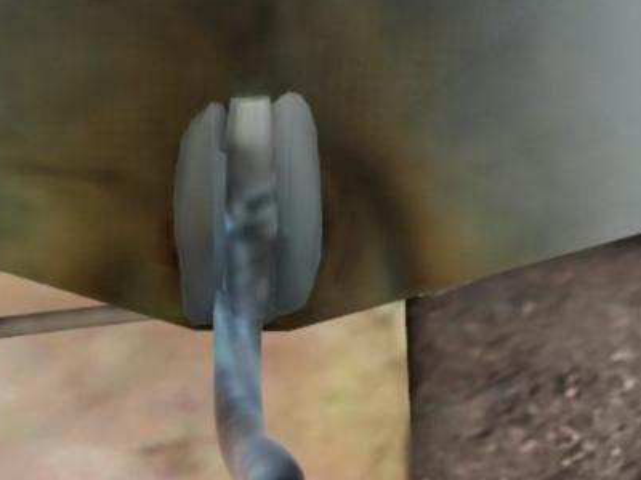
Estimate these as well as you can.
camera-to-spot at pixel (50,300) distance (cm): 27.4
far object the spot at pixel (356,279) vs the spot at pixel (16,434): spot at pixel (16,434)
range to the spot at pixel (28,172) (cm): 13.1
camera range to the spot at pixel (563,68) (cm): 13.0
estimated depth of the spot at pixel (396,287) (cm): 14.8
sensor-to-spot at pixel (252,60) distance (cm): 12.5
